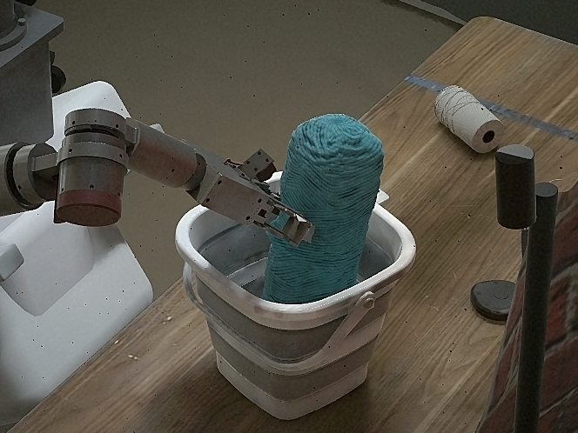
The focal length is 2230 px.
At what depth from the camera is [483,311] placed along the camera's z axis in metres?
2.747

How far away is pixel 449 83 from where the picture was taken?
318.5 centimetres

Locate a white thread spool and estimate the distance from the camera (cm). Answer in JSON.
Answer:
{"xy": [464, 112], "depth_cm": 303.6}

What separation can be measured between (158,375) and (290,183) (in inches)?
12.51

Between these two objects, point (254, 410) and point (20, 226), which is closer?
point (254, 410)

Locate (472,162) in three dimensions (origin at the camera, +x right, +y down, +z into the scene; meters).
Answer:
(0.249, -0.074, 3.027)

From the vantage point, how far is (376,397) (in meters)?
2.629

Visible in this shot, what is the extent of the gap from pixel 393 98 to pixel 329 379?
0.680 metres

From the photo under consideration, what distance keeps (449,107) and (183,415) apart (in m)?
0.686

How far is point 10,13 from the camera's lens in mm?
2897

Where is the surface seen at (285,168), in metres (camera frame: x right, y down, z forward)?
(-0.003, -0.054, 2.509)

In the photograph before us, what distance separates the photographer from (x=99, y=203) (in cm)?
222.8

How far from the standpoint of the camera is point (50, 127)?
3.027 m

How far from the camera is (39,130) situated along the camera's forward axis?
300.7cm

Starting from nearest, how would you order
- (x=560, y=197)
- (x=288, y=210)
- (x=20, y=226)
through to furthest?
1. (x=560, y=197)
2. (x=288, y=210)
3. (x=20, y=226)

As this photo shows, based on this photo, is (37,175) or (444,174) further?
(444,174)

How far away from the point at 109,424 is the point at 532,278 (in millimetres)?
1134

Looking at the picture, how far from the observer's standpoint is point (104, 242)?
10.137 feet
